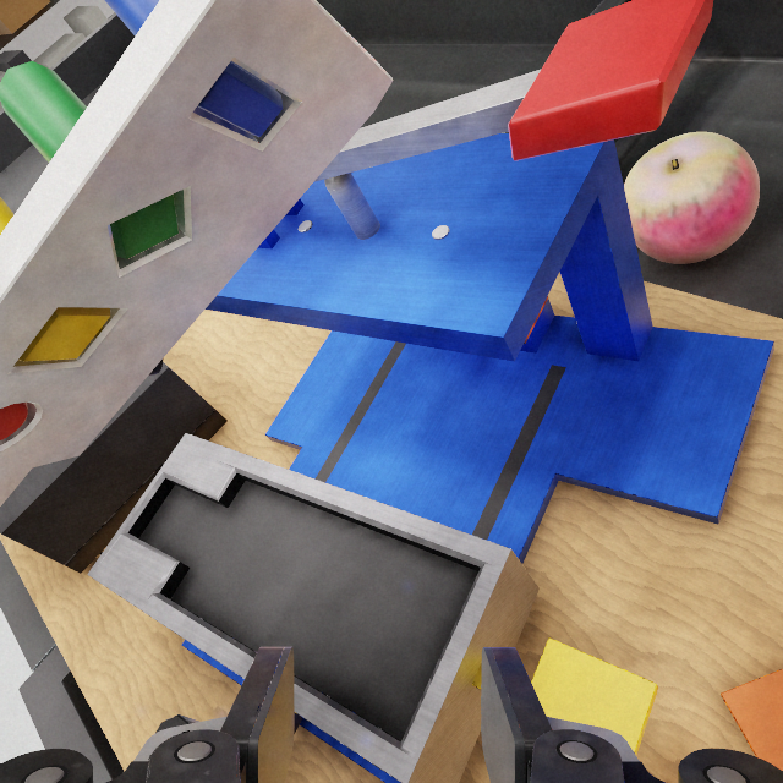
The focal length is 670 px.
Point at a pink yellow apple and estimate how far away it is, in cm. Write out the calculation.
Pixel: (685, 178)
Endpoints: (681, 134), (707, 259)
Size in pixels = √((707 - 681)² + (259 - 134)²) = 128 px
Actual size ≈ 8.1 cm
Distance from the camera = focal length · actual size / size in pixels = 670 · 8.1 / 128 = 42.4 cm
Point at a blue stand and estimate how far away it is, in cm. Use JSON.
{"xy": [493, 414], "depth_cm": 33.8}
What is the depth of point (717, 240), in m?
0.422
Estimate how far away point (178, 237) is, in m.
0.146
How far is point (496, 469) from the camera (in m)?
0.319
